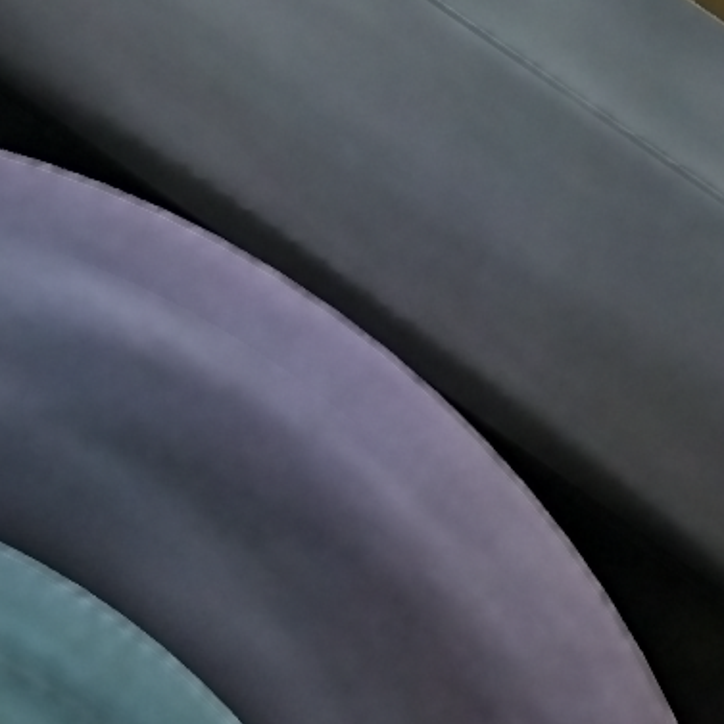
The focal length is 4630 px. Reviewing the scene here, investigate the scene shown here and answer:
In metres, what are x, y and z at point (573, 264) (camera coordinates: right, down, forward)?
(0.023, -0.011, 0.503)

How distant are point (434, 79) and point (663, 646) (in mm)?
108

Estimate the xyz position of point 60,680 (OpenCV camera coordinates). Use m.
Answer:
(-0.036, 0.038, 0.554)

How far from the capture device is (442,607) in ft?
1.834

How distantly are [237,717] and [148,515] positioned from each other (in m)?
0.027

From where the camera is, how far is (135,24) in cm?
53.0

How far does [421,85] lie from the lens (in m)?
0.487

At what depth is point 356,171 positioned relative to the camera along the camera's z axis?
523mm

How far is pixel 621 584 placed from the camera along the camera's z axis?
0.567 metres

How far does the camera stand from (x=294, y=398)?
0.563m

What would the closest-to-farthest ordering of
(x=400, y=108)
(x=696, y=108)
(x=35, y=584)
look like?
(x=696, y=108) < (x=400, y=108) < (x=35, y=584)

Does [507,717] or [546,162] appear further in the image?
[507,717]

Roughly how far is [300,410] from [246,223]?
0.078ft

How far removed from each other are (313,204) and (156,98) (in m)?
0.023

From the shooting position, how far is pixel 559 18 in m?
0.465

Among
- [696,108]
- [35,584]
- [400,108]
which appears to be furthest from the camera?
[35,584]

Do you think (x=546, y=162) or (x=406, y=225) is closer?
(x=546, y=162)

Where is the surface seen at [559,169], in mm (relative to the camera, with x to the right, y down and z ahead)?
(21, -20, 482)

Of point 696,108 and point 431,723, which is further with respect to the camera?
point 431,723

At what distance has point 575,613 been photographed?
1.801ft

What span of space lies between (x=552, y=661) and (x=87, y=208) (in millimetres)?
78

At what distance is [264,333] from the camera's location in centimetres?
56.1
